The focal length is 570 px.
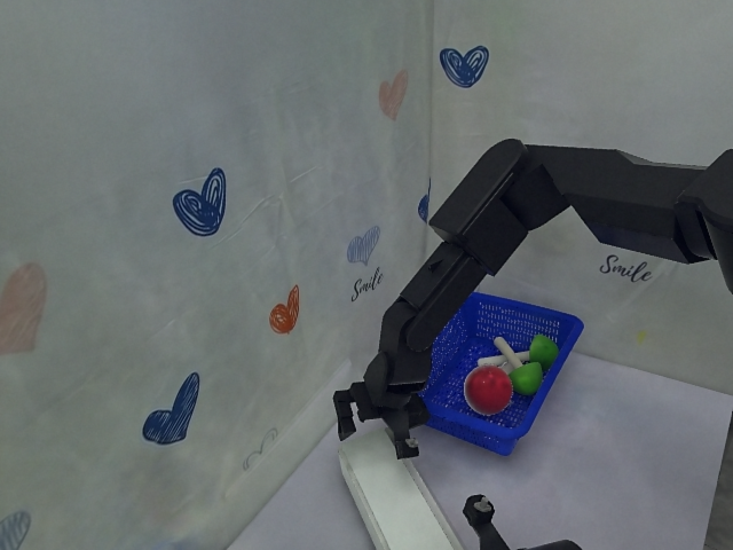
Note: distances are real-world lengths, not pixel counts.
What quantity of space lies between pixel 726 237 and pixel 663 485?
1.859 ft

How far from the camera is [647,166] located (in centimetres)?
61.0

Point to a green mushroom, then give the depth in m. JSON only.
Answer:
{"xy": [529, 378], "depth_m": 1.037}

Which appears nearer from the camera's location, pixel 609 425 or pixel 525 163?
pixel 525 163

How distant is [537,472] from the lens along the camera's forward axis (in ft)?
3.071

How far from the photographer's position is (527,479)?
0.927 meters

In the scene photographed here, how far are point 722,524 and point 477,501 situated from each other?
4.448ft

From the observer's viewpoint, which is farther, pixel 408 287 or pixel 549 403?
pixel 549 403

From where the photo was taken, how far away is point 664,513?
0.852 meters

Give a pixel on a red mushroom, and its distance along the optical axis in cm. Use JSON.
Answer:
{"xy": [491, 379], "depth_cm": 101.5}

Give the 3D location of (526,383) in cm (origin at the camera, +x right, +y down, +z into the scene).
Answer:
(29.2, 19.8, 103.8)

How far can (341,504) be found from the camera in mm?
922

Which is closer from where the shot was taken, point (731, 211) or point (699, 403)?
point (731, 211)

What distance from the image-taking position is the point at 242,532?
0.898 meters

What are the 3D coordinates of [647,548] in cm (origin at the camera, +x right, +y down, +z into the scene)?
(40.1, 39.0, 81.0)

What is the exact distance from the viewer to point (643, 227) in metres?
0.587

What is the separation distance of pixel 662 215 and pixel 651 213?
0.52 inches

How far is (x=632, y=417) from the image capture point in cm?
101.3

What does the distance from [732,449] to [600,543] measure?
129.2 cm
